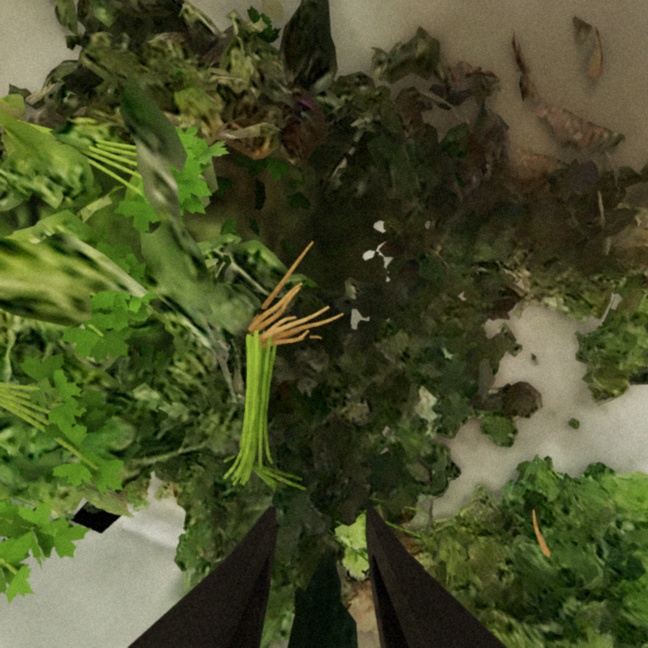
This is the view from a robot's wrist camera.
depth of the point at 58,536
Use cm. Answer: That's 11.9 centimeters.
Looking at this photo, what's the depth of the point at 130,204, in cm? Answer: It's 11.3 centimeters away.
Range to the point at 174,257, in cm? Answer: About 8.9 centimeters.
